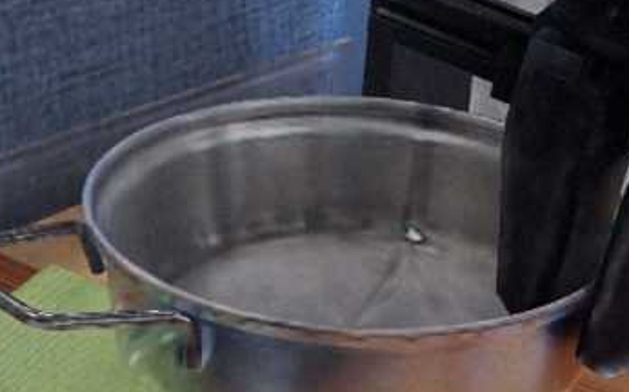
the silver metal pot located at (359, 269) depth (from camera) - 29 centimetres
nearest pick (the spot at (333, 218), the spot at (506, 40)) - the spot at (506, 40)
viewer distance to the spot at (124, 289) - 24 centimetres
depth reading for the spot at (493, 137) - 29 centimetres
